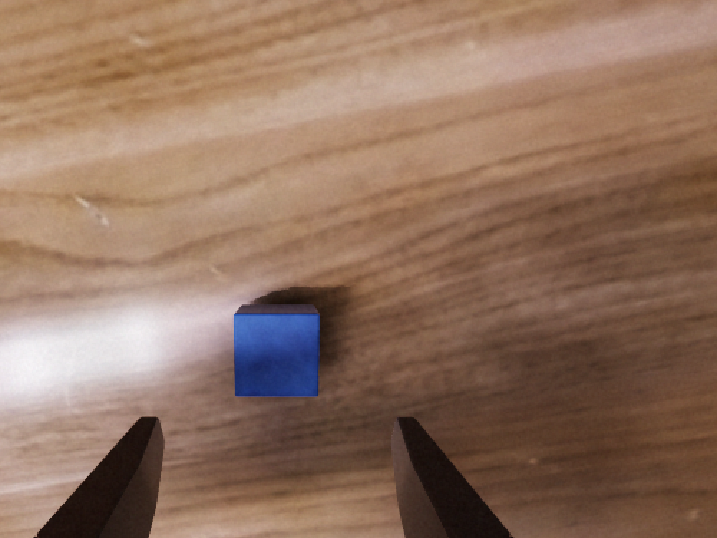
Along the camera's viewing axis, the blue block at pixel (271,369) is fourteen centimetres out.
